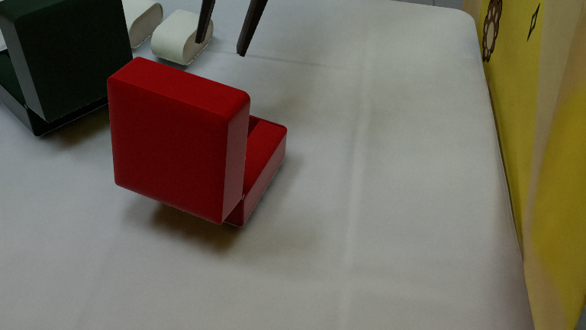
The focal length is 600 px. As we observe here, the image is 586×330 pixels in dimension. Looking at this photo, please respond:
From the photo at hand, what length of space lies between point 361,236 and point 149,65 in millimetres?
239

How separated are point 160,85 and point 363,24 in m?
0.429

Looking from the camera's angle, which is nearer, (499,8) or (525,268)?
(525,268)

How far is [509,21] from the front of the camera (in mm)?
671

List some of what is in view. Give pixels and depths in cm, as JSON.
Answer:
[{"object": "red watch box", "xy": [225, 160], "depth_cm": 44.7}]

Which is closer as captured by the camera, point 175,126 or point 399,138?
point 175,126

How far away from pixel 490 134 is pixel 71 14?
441 mm

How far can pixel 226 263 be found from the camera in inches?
20.40

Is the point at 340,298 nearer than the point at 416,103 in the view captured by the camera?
Yes

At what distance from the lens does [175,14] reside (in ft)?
2.356

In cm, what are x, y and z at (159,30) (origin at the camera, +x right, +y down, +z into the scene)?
(-15.4, -15.5, 69.5)

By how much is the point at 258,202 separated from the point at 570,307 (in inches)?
11.24

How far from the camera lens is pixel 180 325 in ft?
1.556

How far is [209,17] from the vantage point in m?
0.541

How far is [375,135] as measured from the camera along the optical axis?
2.126 feet

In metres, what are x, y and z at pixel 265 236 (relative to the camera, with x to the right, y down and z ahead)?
(-0.024, 0.064, 0.542)

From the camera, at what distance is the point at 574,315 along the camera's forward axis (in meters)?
0.371

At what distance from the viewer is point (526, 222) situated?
1.691 feet
